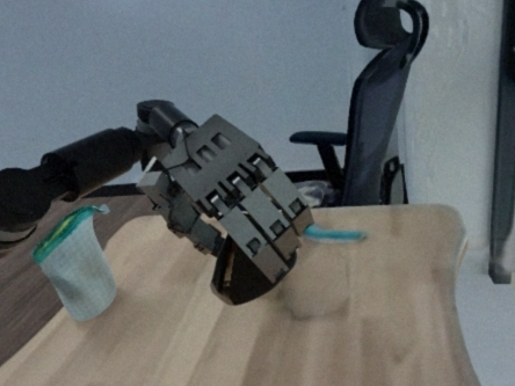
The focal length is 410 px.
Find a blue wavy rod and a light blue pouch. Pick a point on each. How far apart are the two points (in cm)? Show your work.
Blue wavy rod: at (334, 235), depth ≈ 84.2 cm
Light blue pouch: at (81, 260), depth ≈ 73.5 cm
Offset in the image plane ≈ 47.3 cm
Depth offset = 84.2 − 73.5 = 10.7 cm
Straight-line distance = √(offset in the image plane² + depth offset²) = √(47.3² + 10.7²) = 48.5 cm
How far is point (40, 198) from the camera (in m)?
0.508
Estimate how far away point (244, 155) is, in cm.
47.6
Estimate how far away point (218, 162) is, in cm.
49.1
